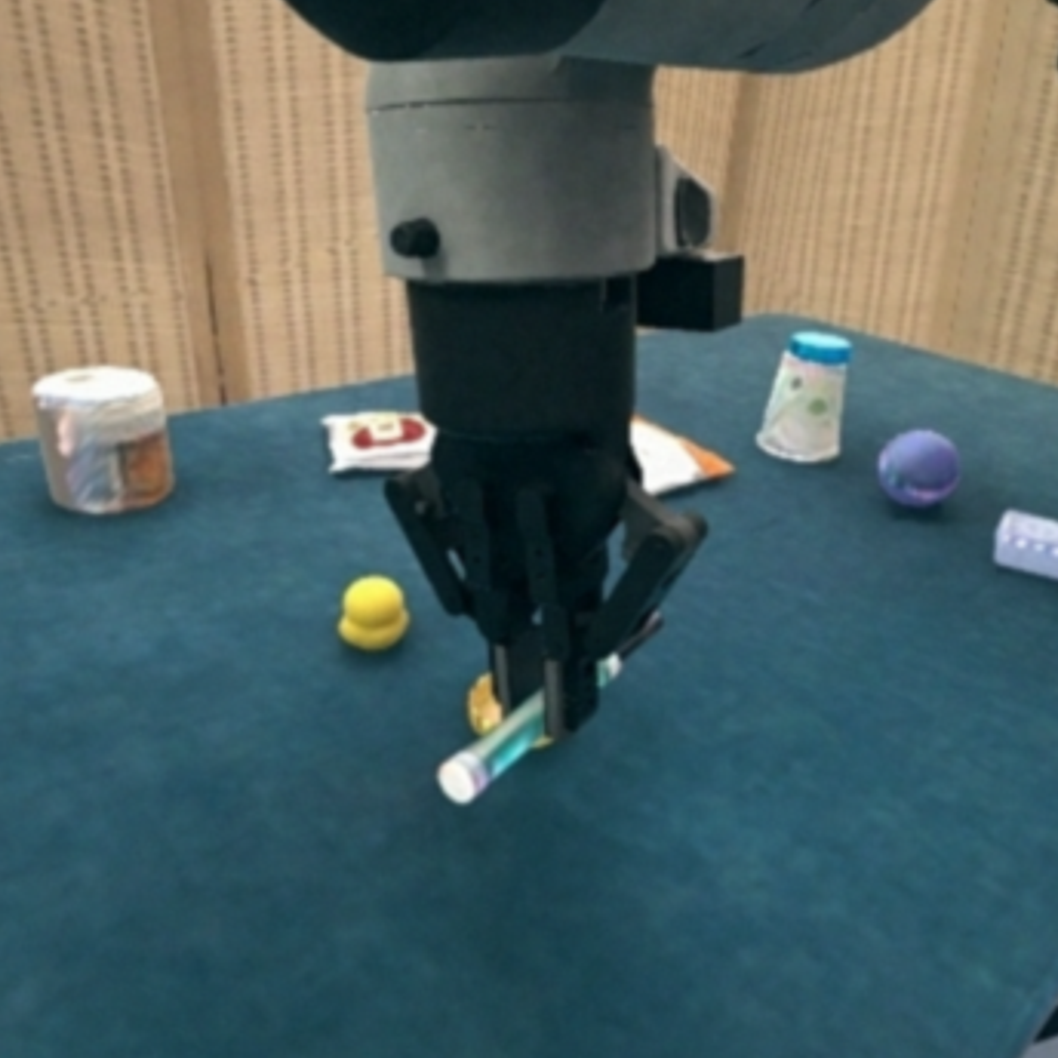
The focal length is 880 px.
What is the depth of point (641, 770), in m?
0.39
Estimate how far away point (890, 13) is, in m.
0.20
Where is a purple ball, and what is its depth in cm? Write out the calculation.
Position in the image: (924, 472)
Edge pixels: (880, 467), (959, 467)
Size in the image = 959 - 880 = 79 px
Physical size ≈ 5.5 cm
Depth = focal length * physical size / size in the image = 880 * 5.5 / 79 = 61.3 cm
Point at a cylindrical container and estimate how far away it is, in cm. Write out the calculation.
Position in the image: (127, 475)
Edge pixels: (97, 406), (113, 513)
Size in the image = sqrt((113 - 97)^2 + (513 - 406)^2) = 108 px
Physical size ≈ 6.8 cm
Depth = focal length * physical size / size in the image = 880 * 6.8 / 108 = 55.4 cm
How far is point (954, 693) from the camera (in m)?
0.46
